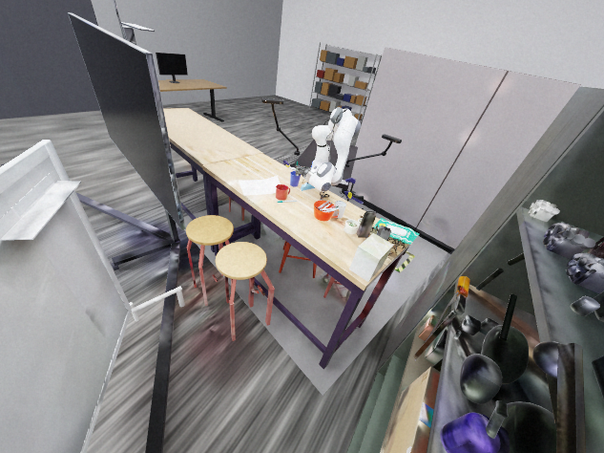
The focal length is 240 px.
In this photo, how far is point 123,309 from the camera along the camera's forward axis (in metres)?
1.511

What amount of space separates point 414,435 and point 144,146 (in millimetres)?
1893

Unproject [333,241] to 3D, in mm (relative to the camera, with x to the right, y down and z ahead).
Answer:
(168, 86, 1365)

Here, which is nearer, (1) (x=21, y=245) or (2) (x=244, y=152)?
(1) (x=21, y=245)

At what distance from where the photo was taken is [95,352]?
3.878 ft

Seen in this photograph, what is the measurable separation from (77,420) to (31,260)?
762 mm

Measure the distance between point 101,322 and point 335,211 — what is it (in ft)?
4.727

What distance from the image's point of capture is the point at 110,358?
4.318 ft

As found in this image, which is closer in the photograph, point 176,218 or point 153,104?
point 153,104

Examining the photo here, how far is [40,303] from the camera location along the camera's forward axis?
2.806 ft

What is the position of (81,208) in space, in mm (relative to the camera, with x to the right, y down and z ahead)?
(-1043, -81, 1121)

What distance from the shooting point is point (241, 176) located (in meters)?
1.812

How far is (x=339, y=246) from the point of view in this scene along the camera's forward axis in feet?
4.392

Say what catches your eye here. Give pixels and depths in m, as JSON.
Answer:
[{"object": "white paper", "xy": [254, 183], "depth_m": 1.746}, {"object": "white box", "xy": [376, 253], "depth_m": 1.090}]

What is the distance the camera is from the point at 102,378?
4.032 feet

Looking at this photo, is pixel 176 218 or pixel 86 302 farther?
pixel 176 218

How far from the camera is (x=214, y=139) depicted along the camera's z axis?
2326 millimetres

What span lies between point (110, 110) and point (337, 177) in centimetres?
185.2
